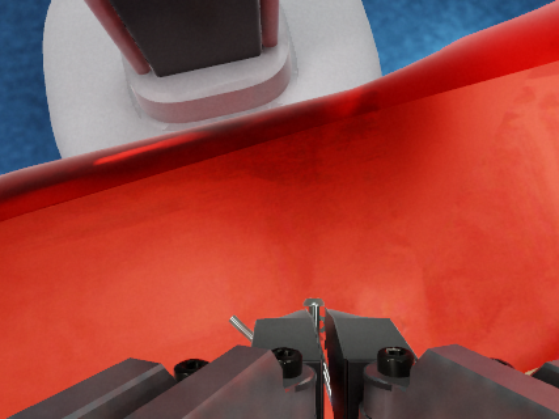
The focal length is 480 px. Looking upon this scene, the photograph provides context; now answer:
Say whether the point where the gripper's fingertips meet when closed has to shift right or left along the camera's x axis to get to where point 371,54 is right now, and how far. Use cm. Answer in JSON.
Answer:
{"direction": "right", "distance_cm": 14.0}

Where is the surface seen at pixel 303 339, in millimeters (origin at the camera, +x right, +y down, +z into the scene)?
(4, 24, 89)

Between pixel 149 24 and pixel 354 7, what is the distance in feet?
1.310

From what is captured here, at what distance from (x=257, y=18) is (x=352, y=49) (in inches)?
9.57

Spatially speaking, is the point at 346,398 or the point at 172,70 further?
the point at 172,70

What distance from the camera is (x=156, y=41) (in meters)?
0.578

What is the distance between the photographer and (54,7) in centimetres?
81.4

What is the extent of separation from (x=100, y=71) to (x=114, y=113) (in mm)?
77

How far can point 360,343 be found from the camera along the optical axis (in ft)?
0.286

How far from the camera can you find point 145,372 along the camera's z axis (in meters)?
0.054

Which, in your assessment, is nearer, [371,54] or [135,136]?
[135,136]

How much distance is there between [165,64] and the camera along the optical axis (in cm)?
64.4

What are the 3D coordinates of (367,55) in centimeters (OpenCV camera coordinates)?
(14.3, -25.0, 78.3)

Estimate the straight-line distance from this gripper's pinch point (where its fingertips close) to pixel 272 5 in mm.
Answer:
516

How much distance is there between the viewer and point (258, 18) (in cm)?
58.6

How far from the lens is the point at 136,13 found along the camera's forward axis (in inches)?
20.19

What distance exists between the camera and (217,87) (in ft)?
2.216

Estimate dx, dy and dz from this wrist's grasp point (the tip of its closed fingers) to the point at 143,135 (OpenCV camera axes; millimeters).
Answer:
(-217, -143, 598)

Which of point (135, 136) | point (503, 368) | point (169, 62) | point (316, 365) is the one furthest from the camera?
point (135, 136)

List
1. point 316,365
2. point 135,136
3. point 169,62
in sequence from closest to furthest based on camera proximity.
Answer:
1. point 316,365
2. point 169,62
3. point 135,136

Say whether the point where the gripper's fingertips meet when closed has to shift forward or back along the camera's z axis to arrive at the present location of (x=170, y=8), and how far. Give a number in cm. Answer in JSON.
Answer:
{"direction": "forward", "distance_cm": 37.6}

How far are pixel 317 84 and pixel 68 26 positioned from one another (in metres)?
0.416

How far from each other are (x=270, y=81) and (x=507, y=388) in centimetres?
67.3

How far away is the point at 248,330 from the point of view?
17.8cm

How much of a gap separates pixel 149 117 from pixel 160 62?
0.123 m

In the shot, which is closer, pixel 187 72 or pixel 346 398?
pixel 346 398

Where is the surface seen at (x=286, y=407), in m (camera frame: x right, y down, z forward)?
(0.001, 0.026, 0.065)
